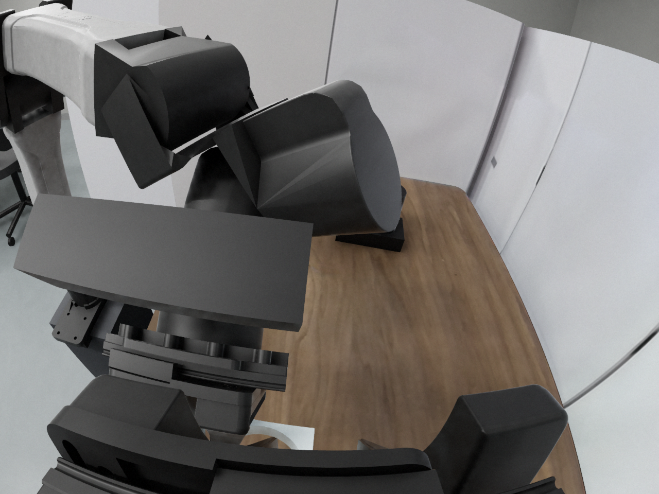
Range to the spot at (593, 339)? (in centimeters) 33.1 centimeters
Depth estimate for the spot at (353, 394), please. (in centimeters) 35.0 centimeters
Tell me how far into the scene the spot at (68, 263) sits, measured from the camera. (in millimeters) 67 millimeters
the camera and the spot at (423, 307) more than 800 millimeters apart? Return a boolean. False
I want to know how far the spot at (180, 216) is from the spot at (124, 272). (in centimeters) 2.1 centimeters
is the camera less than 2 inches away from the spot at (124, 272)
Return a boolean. False
